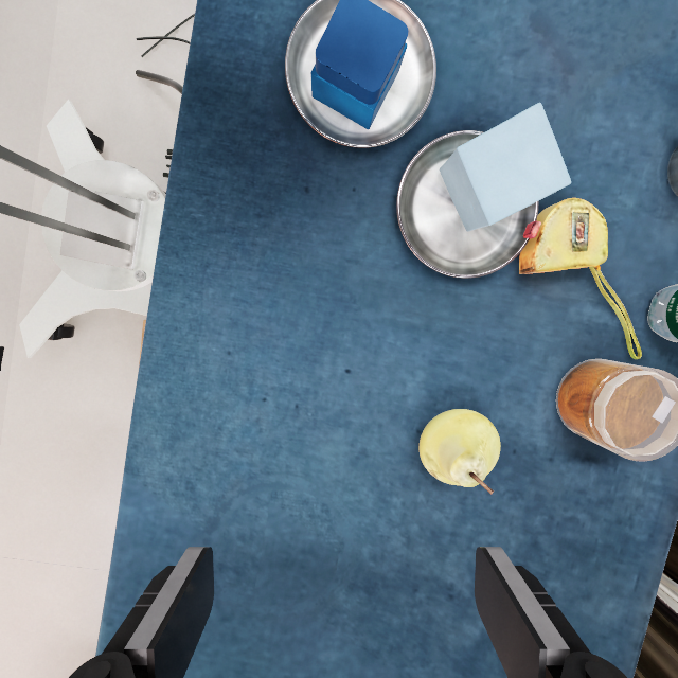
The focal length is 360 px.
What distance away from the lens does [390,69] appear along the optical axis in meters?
0.29

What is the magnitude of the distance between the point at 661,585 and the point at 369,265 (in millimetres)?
736

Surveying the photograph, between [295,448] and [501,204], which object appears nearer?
[501,204]

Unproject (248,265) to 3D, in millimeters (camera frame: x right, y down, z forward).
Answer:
(-89, -73, 359)

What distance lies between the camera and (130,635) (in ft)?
0.29

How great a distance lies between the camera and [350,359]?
37.2 centimetres

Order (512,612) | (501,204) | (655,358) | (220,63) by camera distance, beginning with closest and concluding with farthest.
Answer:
(512,612) → (501,204) → (220,63) → (655,358)

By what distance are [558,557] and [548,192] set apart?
1.261ft

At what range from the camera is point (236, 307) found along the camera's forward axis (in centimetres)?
36.2

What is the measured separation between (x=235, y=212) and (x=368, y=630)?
0.47m

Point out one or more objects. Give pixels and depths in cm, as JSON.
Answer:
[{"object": "yellow wedge", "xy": [554, 249], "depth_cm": 33.9}, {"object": "blue building block", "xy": [354, 74], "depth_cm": 29.2}, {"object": "light blue cube", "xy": [519, 146], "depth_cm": 28.4}, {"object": "clear round jar", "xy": [587, 380], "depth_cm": 34.9}, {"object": "yellow pear", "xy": [453, 447], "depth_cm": 31.6}]

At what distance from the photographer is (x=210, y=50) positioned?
0.34 m

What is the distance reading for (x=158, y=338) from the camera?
1.183ft

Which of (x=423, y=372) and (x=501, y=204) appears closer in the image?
(x=501, y=204)

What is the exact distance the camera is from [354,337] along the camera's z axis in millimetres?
370

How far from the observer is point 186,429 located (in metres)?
0.37

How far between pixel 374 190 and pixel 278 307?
15.0 cm

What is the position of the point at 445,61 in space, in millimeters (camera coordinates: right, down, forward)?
(103, -267, 351)
